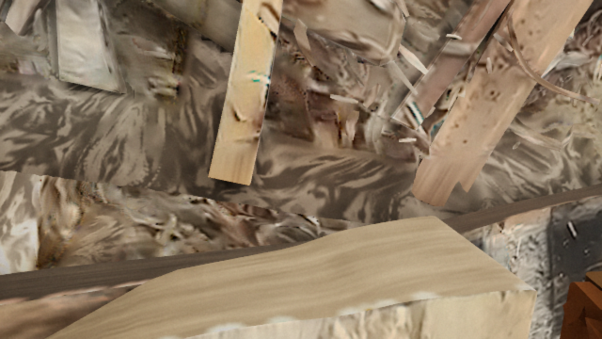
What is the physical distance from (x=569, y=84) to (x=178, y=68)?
20.0 centimetres

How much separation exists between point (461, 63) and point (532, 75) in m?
0.031

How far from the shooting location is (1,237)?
0.695ft

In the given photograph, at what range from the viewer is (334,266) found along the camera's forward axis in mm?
152

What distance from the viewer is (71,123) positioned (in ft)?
0.818

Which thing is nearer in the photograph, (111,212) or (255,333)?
(255,333)

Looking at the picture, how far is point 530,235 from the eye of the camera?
211 mm

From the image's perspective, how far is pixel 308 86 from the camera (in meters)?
0.227

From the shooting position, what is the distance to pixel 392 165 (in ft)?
0.752

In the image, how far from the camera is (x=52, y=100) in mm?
249

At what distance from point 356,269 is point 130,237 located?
11.5 cm

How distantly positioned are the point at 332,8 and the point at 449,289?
0.131 meters

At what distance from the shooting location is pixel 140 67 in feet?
0.820

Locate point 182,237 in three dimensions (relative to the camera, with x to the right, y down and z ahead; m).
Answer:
(-0.053, 0.030, 0.220)

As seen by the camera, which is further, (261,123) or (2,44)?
(2,44)

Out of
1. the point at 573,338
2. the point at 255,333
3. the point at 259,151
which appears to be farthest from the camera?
the point at 259,151

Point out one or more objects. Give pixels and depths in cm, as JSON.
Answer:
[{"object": "thin yellow wood strip", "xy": [239, 139], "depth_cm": 22.4}]

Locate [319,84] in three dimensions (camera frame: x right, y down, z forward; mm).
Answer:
(8, -39, 224)
